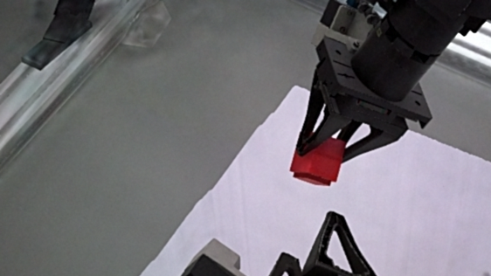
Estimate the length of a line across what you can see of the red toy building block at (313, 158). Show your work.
True size ≈ 4.2 cm
Edges: (294, 153), (340, 165)
Size in pixels = √((340 - 294)² + (165 - 153)²) = 48 px
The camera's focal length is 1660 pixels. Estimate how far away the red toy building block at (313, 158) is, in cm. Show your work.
Depth = focal length · true size / size in pixels = 1660 · 4.2 / 48 = 145.2 cm
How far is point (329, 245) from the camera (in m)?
1.575
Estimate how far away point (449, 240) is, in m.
1.580
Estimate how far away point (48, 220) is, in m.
2.368
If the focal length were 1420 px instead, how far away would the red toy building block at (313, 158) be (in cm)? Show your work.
Depth = focal length · true size / size in pixels = 1420 · 4.2 / 48 = 124.2 cm
